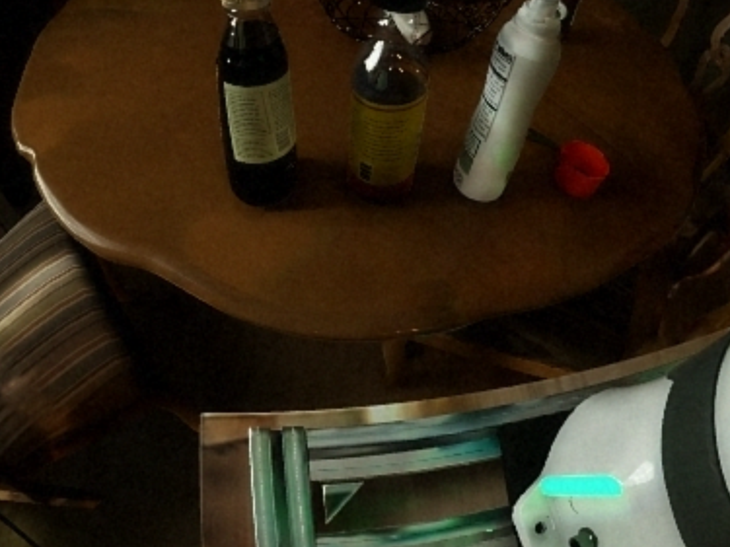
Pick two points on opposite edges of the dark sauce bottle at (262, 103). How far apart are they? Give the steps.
Physical span ≈ 5.6 cm
Endpoints: (218, 108), (291, 100)
Span in pixels = √((291 − 218)² + (108 − 100)²) = 73 px
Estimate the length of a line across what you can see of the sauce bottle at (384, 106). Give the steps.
Physical span ≈ 5.8 cm
Endpoints: (350, 105), (425, 108)
Span in pixels = √((425 − 350)² + (108 − 105)²) = 75 px
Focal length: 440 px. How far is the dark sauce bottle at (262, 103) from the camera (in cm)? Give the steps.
Depth = focal length × physical span / span in pixels = 440 × 5.6 / 73 = 33.8 cm
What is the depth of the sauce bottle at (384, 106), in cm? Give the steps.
Depth = focal length × physical span / span in pixels = 440 × 5.8 / 75 = 34.0 cm
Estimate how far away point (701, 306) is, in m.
1.185
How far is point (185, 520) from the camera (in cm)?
78.9
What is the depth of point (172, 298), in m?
1.142
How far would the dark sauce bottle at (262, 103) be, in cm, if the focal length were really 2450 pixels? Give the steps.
Depth = focal length × physical span / span in pixels = 2450 × 5.6 / 73 = 187.9 cm
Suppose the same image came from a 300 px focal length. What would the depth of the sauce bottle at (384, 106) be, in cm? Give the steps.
Depth = focal length × physical span / span in pixels = 300 × 5.8 / 75 = 23.2 cm
